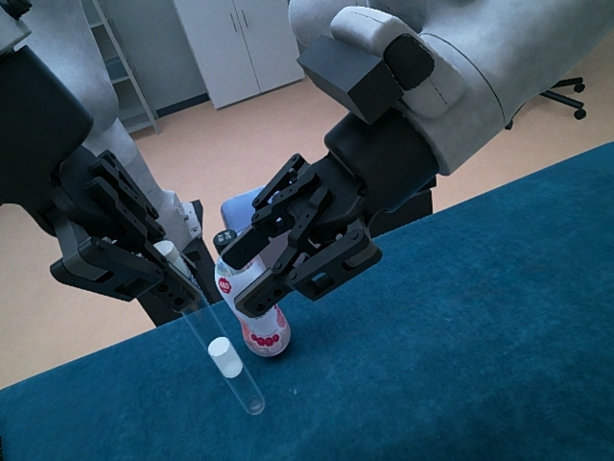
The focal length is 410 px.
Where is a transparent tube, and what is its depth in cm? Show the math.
Position in the image: (221, 341)
Endpoints: (213, 361), (234, 348)
Span in the image = √((234 − 213)² + (361 − 348)²) = 25 px
Real span ≈ 2.0 cm
Distance = focal length × real span / span in the image = 410 × 2.0 / 25 = 32.8 cm
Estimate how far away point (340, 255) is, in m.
0.251
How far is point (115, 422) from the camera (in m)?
0.579
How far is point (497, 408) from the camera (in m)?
0.474
